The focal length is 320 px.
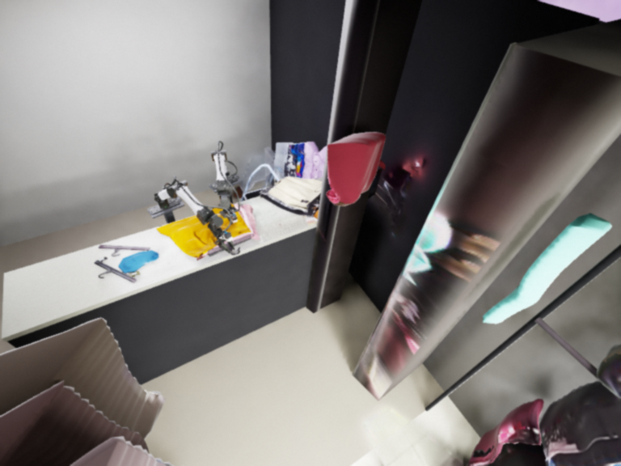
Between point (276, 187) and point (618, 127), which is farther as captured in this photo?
point (276, 187)

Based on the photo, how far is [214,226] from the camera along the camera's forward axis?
1.817 m

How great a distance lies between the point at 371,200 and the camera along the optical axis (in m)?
2.634

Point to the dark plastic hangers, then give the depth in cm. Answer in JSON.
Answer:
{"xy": [124, 276], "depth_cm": 183.6}

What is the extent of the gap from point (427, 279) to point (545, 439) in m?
1.010

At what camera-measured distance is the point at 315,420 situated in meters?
2.437

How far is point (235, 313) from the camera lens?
8.243ft

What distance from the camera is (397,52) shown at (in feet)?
4.943

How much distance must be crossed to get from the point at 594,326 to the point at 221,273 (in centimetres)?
198.3

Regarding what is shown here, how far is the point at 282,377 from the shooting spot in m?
2.630

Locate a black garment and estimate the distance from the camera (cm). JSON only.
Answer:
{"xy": [314, 204], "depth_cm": 227.2}

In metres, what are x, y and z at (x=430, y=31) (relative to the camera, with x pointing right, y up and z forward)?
(0.629, 1.053, 1.692)

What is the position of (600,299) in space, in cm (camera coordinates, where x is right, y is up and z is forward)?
(127.7, -29.4, 142.3)

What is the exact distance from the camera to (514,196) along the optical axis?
3.440 ft

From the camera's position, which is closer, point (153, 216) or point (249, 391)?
point (153, 216)

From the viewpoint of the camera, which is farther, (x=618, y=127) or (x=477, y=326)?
(x=477, y=326)

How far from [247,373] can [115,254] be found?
54.86 inches

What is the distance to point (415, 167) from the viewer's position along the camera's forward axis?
209.7cm

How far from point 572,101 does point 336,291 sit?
2.382 metres
